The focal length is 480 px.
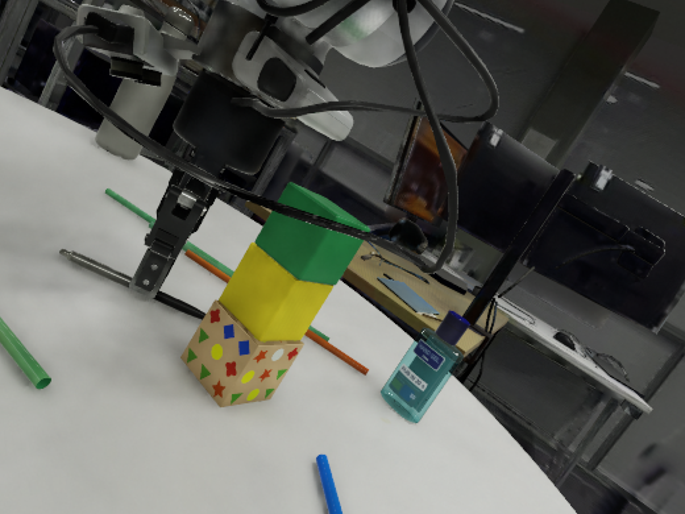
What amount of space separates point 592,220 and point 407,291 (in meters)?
0.52

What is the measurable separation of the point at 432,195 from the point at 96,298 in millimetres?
1950

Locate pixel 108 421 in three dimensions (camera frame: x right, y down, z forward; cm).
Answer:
(-12.8, 9.0, 26.2)

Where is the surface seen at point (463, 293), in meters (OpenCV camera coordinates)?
(0.450, 0.135, 1.805)

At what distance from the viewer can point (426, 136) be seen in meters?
1.85

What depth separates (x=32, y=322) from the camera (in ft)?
0.98

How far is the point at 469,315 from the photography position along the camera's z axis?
121.6cm

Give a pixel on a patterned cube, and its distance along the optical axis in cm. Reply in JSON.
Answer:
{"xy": [224, 338], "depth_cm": 33.5}

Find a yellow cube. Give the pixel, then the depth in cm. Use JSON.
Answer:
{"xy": [295, 307], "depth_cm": 33.3}

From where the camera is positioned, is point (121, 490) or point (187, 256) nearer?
point (121, 490)

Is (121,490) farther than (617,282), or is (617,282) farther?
(617,282)

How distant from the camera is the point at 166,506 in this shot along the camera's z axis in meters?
0.23

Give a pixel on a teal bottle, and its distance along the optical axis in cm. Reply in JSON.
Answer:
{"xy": [403, 393], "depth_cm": 48.1}

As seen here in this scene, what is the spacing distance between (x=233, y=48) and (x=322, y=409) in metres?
0.29

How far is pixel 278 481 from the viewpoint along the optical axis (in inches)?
11.59

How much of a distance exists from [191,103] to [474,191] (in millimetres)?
1246

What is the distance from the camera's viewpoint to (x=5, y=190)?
447 mm

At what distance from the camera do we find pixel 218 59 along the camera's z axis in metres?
0.33

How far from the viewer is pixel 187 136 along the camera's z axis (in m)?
0.35

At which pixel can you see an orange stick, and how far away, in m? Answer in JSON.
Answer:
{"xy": [361, 371], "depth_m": 0.524}

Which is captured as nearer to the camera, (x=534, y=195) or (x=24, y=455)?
(x=24, y=455)
